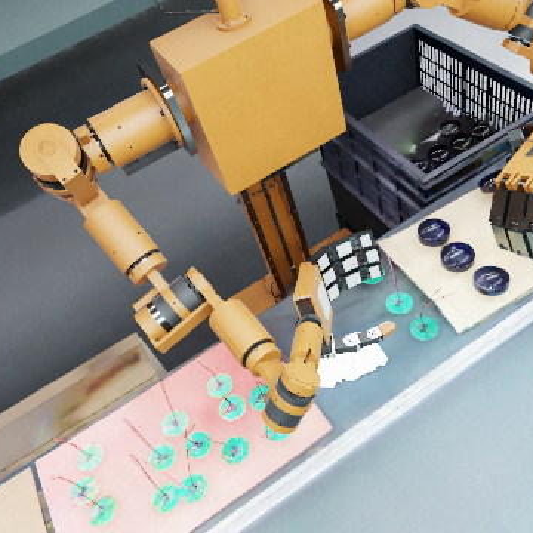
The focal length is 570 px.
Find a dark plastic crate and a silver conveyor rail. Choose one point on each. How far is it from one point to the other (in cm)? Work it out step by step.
Dark plastic crate: pixel (393, 178), depth ≈ 160.4 cm
Silver conveyor rail: pixel (342, 446), depth ≈ 110.6 cm
Offset in the image plane ≈ 62.2 cm
Depth offset = 160.4 − 110.6 = 49.8 cm
Total distance = √(offset in the image plane² + depth offset²) = √(62.2² + 49.8²) = 79.7 cm
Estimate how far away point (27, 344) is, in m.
2.513
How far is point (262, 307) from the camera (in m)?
1.963
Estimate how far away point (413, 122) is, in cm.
189.0
